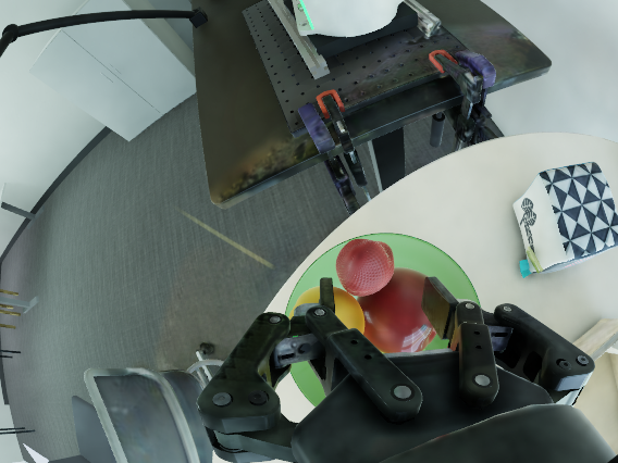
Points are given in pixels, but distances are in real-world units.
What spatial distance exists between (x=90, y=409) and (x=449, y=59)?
2.098 meters

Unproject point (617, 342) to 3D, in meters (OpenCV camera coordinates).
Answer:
(0.281, 0.102, 0.143)

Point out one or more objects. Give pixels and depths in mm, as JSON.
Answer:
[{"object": "red fruit", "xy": [360, 272], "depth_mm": 195}, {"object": "patterned toy block", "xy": [573, 210], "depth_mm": 169}]

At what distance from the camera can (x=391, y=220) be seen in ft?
0.999

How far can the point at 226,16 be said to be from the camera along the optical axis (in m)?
0.590

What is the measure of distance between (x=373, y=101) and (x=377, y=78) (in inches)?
1.49

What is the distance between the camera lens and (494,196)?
27.3cm

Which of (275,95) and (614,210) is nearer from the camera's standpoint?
(614,210)

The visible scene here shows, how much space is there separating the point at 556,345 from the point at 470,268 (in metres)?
0.197

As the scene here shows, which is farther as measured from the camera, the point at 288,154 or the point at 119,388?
the point at 119,388

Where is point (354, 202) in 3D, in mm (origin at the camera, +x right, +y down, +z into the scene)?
(60, -38, 382)

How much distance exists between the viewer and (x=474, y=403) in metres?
0.064

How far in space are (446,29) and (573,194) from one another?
351 mm

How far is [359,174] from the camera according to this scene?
0.386m

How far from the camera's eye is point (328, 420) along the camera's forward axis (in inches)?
2.64

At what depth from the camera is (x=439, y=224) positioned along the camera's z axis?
286 millimetres

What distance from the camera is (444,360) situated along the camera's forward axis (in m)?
0.087

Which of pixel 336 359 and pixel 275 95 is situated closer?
pixel 336 359
